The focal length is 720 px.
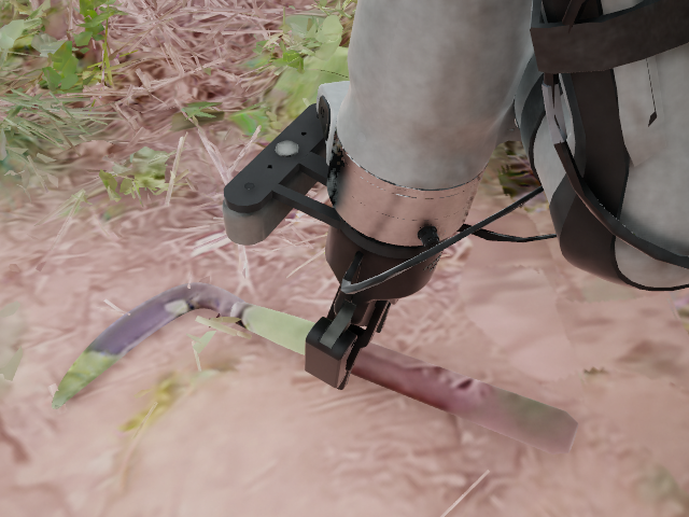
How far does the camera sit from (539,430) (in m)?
0.50

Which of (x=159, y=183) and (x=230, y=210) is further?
(x=159, y=183)

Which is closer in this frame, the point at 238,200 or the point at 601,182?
the point at 601,182

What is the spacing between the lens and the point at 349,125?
378 millimetres

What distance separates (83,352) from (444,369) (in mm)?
306

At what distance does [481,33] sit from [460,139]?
0.200 ft

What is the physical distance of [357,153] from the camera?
0.38 meters

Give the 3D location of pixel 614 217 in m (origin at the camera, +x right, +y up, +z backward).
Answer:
(0.108, 0.017, -0.286)

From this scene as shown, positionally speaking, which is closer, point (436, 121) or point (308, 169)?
point (436, 121)

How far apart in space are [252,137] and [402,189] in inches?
18.90

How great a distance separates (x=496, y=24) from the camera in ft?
1.00

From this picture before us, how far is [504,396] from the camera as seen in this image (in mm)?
516

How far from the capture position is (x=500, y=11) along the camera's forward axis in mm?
301

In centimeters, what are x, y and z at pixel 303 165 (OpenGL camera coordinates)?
(-2.6, 5.9, -45.5)

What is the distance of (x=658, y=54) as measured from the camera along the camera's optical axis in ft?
0.80

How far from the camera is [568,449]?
0.50 m

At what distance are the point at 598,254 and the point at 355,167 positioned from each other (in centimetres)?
13.5
